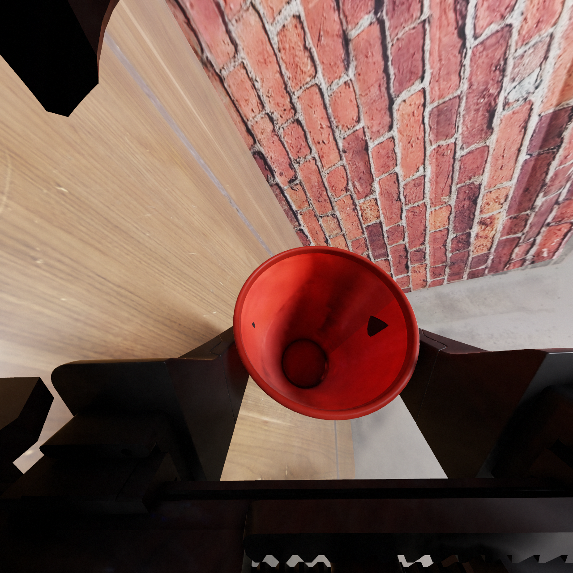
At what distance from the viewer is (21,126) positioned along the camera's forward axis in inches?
5.64

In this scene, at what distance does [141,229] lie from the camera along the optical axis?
8.04 inches

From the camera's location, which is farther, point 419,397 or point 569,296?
point 569,296

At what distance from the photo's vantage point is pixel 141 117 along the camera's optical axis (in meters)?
0.239

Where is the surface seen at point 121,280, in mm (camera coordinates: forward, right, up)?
(176, -174, 7)

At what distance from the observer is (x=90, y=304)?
153mm

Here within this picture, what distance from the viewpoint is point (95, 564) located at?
2.8cm

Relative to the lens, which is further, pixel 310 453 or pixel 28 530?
pixel 310 453

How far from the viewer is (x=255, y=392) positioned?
29.9 cm

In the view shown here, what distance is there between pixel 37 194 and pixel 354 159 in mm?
633

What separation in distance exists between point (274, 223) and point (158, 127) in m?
0.331

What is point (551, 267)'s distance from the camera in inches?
28.58

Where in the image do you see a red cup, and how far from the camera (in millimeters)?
[318, 335], 179 millimeters

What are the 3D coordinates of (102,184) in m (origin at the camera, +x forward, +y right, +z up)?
(0.182, -0.201, 0.112)

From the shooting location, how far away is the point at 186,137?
0.304 m

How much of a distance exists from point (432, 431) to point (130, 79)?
1.578ft

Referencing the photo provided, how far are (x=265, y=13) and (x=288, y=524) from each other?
684 millimetres

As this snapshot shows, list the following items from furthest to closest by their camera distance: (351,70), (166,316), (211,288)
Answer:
(351,70), (211,288), (166,316)
